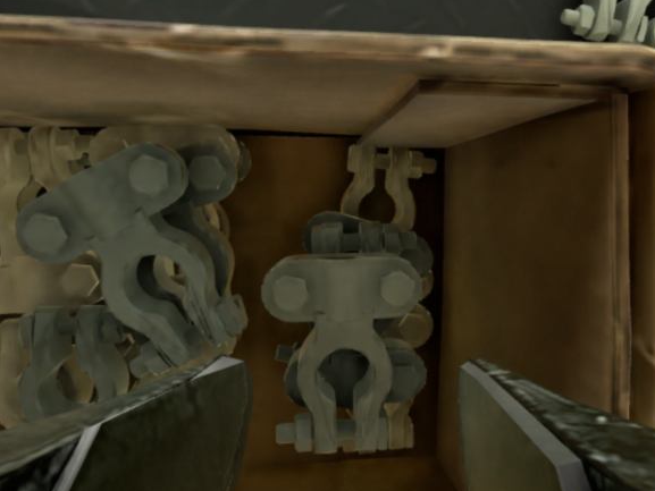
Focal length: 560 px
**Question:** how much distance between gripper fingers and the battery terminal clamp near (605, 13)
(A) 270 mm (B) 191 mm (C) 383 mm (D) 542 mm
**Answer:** (B) 191 mm

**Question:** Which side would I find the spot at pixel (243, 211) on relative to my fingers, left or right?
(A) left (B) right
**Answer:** (A) left

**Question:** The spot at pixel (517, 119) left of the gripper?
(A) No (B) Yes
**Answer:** (A) No

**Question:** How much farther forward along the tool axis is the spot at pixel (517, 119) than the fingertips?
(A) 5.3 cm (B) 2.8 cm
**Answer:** (A) 5.3 cm

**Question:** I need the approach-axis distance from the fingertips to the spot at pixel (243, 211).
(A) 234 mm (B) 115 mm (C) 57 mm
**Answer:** (B) 115 mm

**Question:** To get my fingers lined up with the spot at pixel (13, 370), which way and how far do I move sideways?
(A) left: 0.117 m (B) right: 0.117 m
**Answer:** (A) left: 0.117 m

